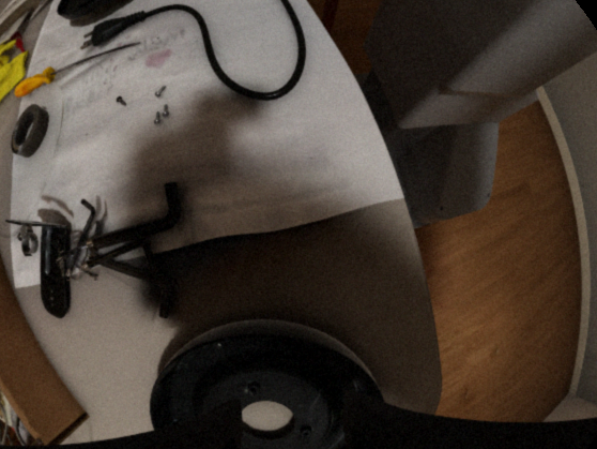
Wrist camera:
pixel (200, 314) left/right from fingers: left: 5.7 cm
lateral correction for the power plug at (120, 25): left
in-plane offset from the gripper axis to the black cord at (263, 96): left: 1.7 cm, then up: 15.3 cm
the power plug at (120, 25) offset from fingertips along pointing direction: 6.3 cm
the black metal bracket at (54, 295) sideways correction: left: 19.1 cm
fingertip line-up move for pixel (325, 204): right: 2.2 cm, then up: 8.2 cm
wrist-cam vertical offset from the gripper axis to the black metal bracket at (54, 295): up: 1.3 cm
gripper advance to level with the black cord at (263, 96): 7.2 cm
